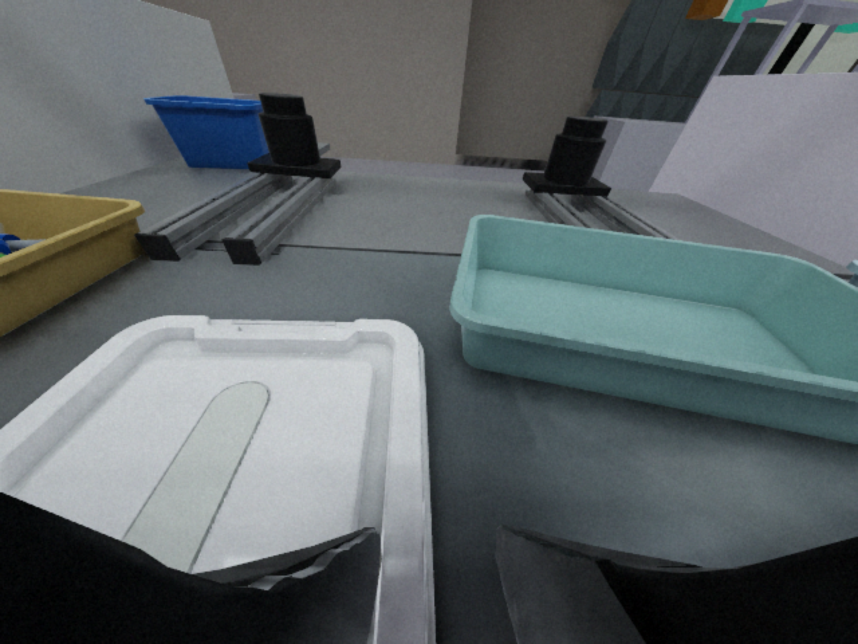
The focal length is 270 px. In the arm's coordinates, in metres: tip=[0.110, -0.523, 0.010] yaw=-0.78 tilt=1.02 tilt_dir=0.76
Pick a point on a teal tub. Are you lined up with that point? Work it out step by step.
Teal tub: at (626, 294)
Spot straight below the gripper: (429, 547)
Error right in the image ~ 0.226 m
Error up in the image ~ 0.228 m
Image right, in the arm's axes = (cos(yaw), sin(yaw)) = (cos(-0.78), sin(-0.78)) = (0.711, -0.703)
Image up, in the arm's axes = (-sin(yaw), cos(yaw)) = (0.703, 0.711)
Move = error right * image right + error up * image up = 0.226 * (0.711, -0.703) + 0.228 * (0.703, 0.711) = (0.321, 0.003) m
New position = tip + move = (0.110, -0.523) + (0.321, 0.003) = (0.431, -0.520) m
Distance to move = sqrt(0.321**2 + 0.003**2) = 0.321 m
Lined up (within 0.02 m)? 0.321 >= 0.02, so no
